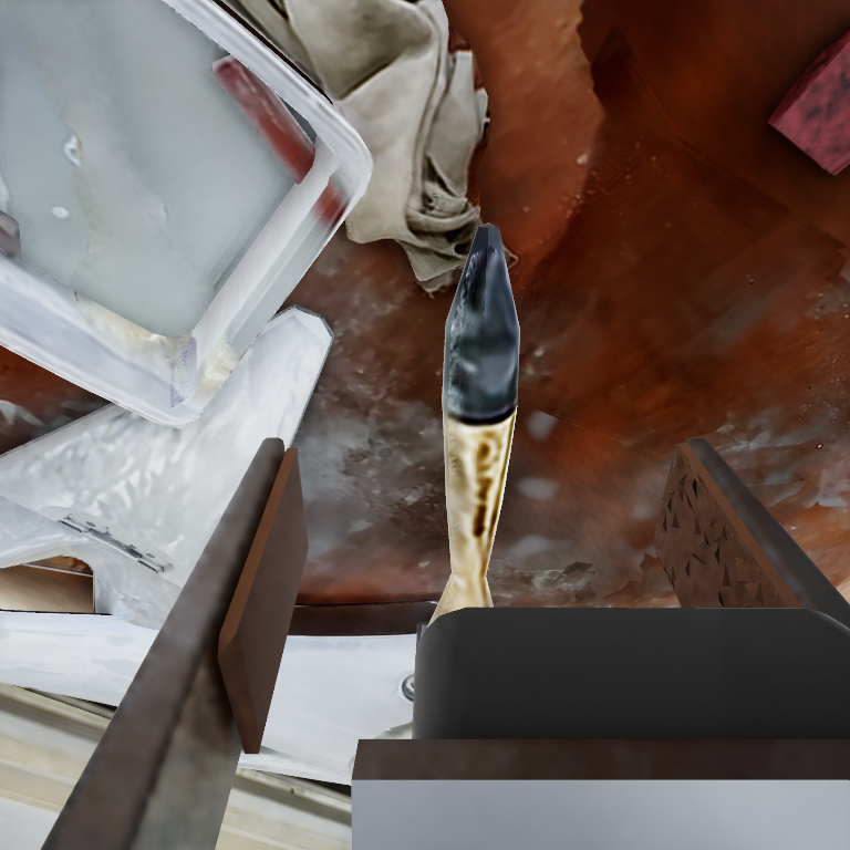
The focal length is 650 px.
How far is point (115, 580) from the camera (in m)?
0.419
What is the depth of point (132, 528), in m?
0.356
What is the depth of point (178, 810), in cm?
7.1
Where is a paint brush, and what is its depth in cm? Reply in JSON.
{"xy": [480, 470], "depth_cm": 15.3}
